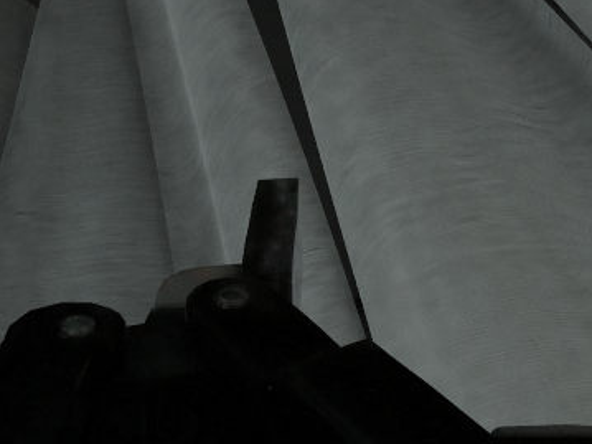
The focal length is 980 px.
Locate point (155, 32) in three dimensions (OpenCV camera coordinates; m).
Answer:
(-0.158, -0.214, 1.100)

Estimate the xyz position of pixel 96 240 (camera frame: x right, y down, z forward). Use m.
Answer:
(-0.168, 0.015, 0.826)

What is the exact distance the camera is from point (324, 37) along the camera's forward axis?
714 mm

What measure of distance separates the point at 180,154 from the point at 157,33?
25.0 cm

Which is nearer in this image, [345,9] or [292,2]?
[345,9]

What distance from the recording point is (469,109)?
0.624m

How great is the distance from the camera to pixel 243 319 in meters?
0.116

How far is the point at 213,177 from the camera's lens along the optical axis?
2.464 feet

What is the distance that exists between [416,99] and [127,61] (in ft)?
1.898

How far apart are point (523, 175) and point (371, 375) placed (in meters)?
0.487

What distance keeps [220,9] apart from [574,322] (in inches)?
20.42

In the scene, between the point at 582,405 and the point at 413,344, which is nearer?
the point at 582,405

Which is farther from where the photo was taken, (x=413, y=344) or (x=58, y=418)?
(x=413, y=344)

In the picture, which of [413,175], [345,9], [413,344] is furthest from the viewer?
[345,9]

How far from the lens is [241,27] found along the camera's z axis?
83.7cm

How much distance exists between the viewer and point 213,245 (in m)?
0.774

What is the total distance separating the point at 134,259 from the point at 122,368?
0.699 metres

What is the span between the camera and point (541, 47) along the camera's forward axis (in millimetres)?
725

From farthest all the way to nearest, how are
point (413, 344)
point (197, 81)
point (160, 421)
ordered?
point (197, 81) → point (413, 344) → point (160, 421)

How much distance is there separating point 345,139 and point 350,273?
1.297m

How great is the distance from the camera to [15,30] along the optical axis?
136.0 centimetres

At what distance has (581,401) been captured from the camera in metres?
0.419

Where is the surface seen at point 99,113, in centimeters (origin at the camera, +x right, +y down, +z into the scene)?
(-20.5, -11.4, 102.0)
